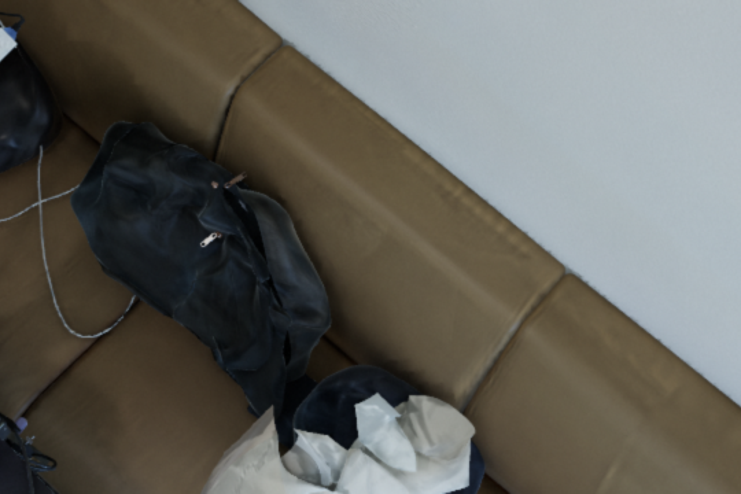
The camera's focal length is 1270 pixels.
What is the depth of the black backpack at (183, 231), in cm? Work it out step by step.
True size ~ 49.6 cm
Edge pixels: (98, 152), (312, 349)
Size in the image = sqrt((312 - 98)**2 + (349 - 152)**2) = 291 px
Distance from the camera = focal length * true size / size in the image = 1270 * 49.6 / 291 = 216.5 cm
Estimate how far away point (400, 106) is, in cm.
195.5
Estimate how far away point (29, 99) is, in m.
2.345
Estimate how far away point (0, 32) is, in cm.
203.3
